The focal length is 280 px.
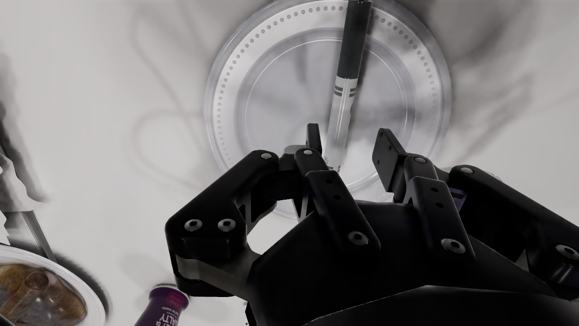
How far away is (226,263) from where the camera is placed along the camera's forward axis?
3.16 inches

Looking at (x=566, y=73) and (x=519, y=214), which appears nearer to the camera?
(x=519, y=214)

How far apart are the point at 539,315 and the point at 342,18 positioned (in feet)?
0.60

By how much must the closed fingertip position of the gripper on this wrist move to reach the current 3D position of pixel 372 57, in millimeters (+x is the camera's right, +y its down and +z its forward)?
(25, -61, 28)

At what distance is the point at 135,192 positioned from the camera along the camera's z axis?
26.9cm

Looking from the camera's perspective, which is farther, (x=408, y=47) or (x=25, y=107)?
(x=25, y=107)

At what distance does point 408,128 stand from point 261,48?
0.424 feet

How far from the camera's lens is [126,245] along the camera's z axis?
0.31 metres

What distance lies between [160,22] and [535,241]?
0.771 ft

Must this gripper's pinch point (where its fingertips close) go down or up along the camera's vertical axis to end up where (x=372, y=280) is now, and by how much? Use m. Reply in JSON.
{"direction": "down", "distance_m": 0.044}

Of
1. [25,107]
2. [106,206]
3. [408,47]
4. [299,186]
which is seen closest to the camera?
[299,186]

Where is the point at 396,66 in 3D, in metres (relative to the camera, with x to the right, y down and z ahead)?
(0.077, -0.069, 0.199)

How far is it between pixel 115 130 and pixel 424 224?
0.817 ft

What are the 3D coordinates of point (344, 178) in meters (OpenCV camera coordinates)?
(0.050, 0.014, 0.250)

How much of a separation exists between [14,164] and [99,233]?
0.10 meters

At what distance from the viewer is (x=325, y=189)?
0.09 m

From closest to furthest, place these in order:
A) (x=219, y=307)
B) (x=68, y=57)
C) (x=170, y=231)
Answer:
(x=170, y=231) < (x=68, y=57) < (x=219, y=307)

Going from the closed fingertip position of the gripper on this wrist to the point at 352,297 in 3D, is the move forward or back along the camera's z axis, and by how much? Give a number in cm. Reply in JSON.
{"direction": "back", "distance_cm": 10.4}

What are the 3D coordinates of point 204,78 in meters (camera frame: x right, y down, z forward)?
(-0.065, -0.065, 0.213)

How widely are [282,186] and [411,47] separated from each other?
13.9 cm

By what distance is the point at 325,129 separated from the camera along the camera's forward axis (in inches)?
8.97

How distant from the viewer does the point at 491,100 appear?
0.698 feet

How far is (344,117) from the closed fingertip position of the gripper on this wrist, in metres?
0.04

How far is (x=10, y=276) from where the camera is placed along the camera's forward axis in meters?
0.31

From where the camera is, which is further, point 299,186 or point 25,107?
point 25,107

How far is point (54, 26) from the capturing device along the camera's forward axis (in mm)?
199

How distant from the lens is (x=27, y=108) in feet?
0.76
